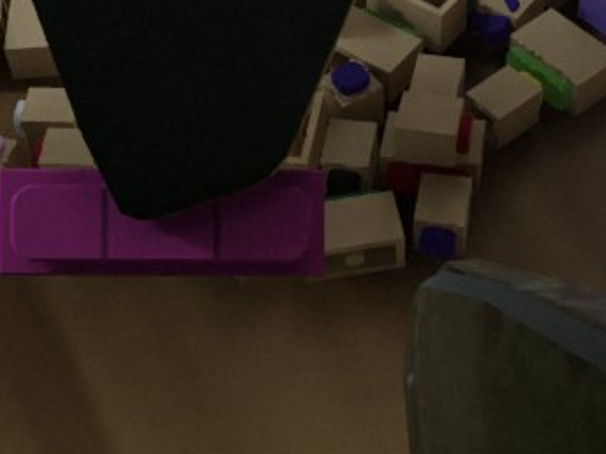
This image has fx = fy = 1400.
Of the point at x=464, y=419 and the point at x=73, y=328, the one farther from the camera is the point at x=73, y=328.
The camera's distance to the point at x=372, y=136 comes out to 9.0 inches.
From the viewpoint of this photo, the point at x=358, y=71 is 9.2 inches away.
Relative to the camera, the point at x=286, y=324 sits at a depth of 8.6 inches.
